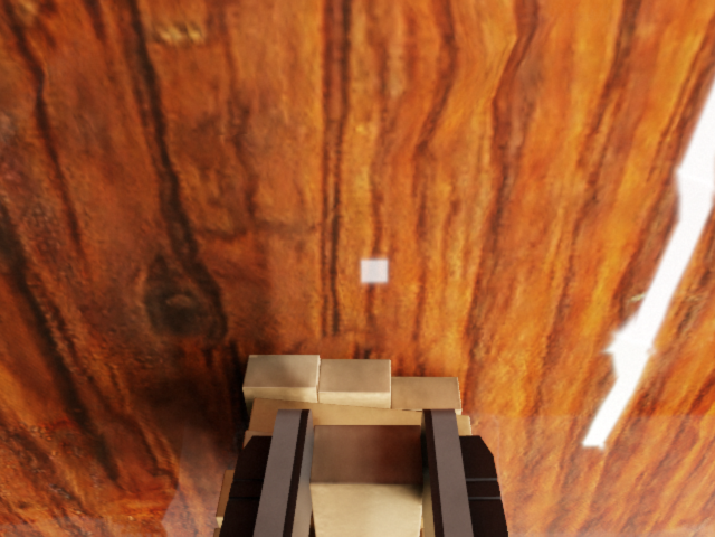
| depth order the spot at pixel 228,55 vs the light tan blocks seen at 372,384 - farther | the light tan blocks seen at 372,384 |
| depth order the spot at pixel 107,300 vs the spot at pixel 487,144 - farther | the spot at pixel 107,300 |
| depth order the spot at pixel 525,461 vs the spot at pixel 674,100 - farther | the spot at pixel 525,461 |
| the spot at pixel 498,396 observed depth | 9.1 inches |
